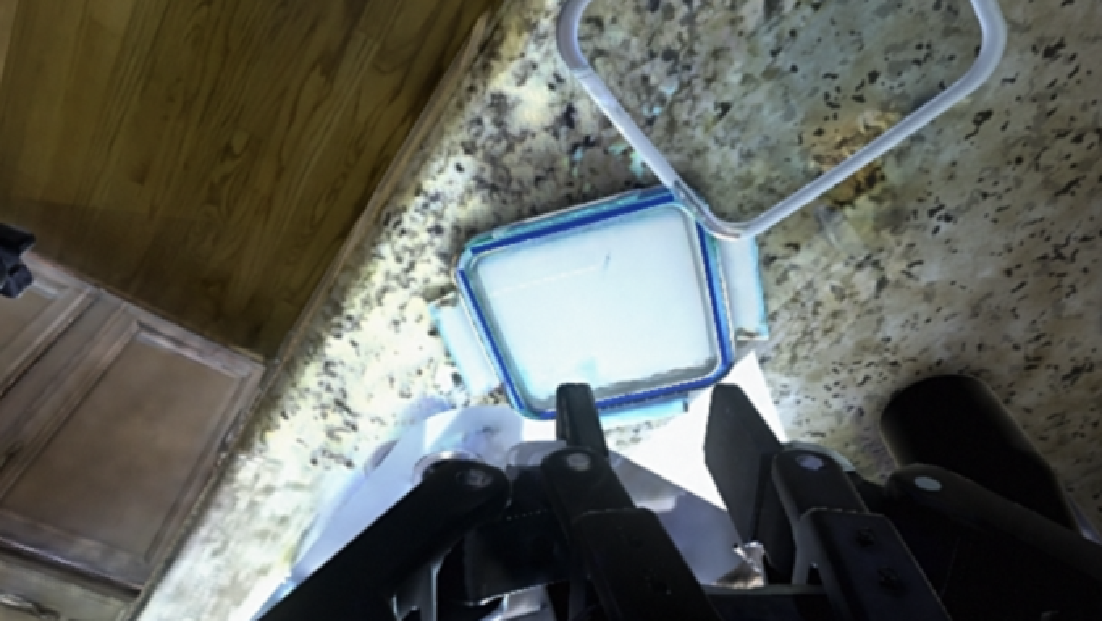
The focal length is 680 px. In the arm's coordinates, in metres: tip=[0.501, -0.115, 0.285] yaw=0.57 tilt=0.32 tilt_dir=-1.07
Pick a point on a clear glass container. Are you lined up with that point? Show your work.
Clear glass container: at (769, 39)
Going straight down, the gripper lands at: (592, 74)
Error right in the picture ≈ 0.095 m
Error up in the picture ≈ 0.024 m
Picture right, in the arm's axes = (cos(yaw), sin(yaw)) = (cos(0.57), sin(0.57)) = (0.842, 0.540)
Picture up, in the arm's axes = (-sin(yaw), cos(yaw)) = (-0.540, 0.842)
Move = error right * picture right + error up * picture up = 0.095 * (0.842, 0.540) + 0.024 * (-0.540, 0.842) = (0.067, 0.072) m
New position = tip + move = (0.501, -0.115) + (0.067, 0.072) = (0.568, -0.043) m
Distance to move = sqrt(0.067^2 + 0.072^2) = 0.098 m
Lined up (within 0.02 m)? 0.098 >= 0.02, so no
